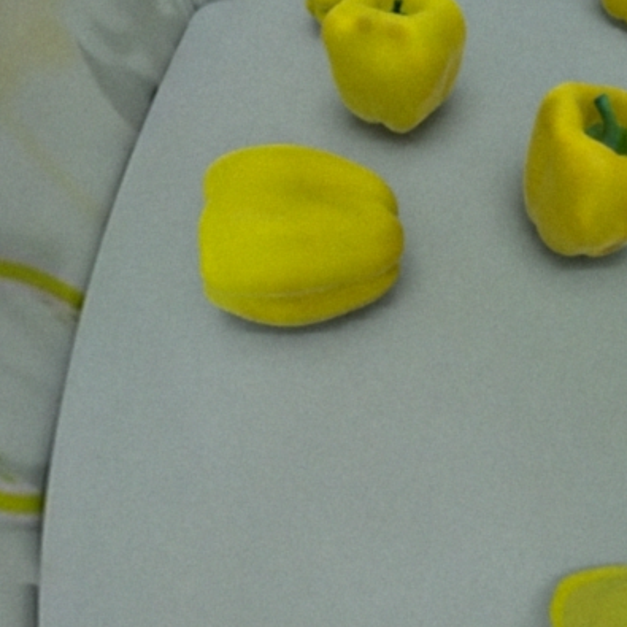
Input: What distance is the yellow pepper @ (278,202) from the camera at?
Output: 0.18m
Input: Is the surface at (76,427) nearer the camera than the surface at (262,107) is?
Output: yes
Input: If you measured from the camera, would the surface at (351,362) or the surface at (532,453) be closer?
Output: the surface at (532,453)
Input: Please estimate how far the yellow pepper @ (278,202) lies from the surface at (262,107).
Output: 0.16m
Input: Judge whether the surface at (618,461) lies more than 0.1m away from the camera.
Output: yes
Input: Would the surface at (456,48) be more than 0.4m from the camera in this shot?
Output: no
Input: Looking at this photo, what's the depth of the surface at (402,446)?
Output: 0.20m
